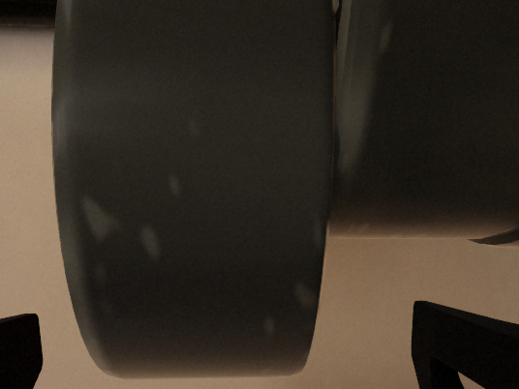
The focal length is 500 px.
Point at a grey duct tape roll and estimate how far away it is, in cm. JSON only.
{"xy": [156, 106], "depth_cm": 8.5}
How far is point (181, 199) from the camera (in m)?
0.09
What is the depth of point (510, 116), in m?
0.09
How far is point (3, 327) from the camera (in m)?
0.10
